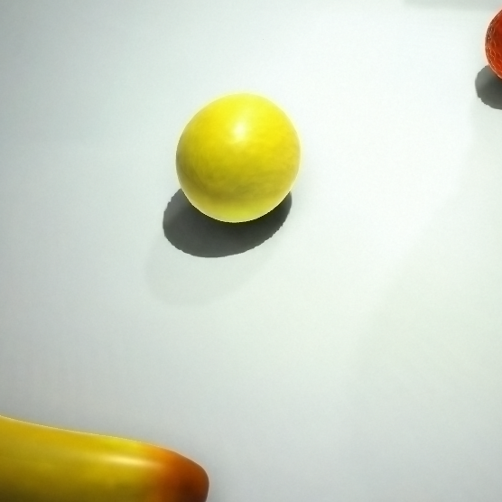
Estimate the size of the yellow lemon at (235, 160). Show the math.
Real size ≈ 5.7 cm
Endpoints: (192, 204), (284, 112)
Apparent size = sqrt((284 - 192)^2 + (204 - 112)^2) = 130 px
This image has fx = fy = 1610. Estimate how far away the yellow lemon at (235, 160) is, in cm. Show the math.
Depth = focal length * real size / apparent size = 1610 * 5.7 / 130 = 70.6 cm
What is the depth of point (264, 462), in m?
0.613
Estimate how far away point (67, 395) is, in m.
0.648
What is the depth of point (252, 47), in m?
0.824
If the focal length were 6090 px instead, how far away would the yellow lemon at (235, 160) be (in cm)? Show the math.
Depth = focal length * real size / apparent size = 6090 * 5.7 / 130 = 267.0 cm
